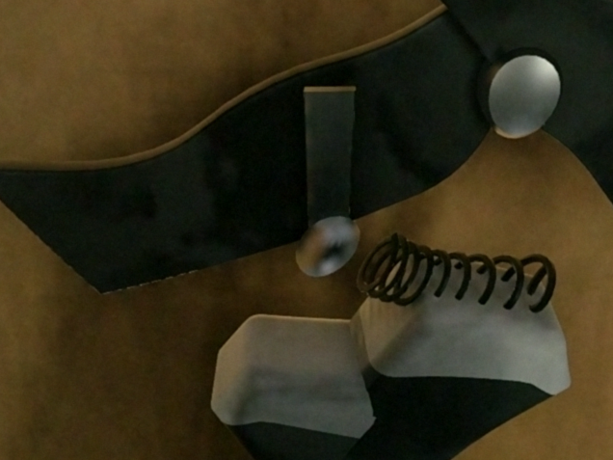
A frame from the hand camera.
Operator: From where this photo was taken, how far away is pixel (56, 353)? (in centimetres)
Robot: Approximately 14.6cm
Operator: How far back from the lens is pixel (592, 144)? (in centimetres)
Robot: Approximately 9.6cm
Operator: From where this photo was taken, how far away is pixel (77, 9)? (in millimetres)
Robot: Approximately 130mm
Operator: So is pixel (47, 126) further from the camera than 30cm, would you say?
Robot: No
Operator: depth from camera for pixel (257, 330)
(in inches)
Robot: Approximately 4.3in
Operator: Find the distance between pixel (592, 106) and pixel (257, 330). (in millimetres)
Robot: Approximately 38mm
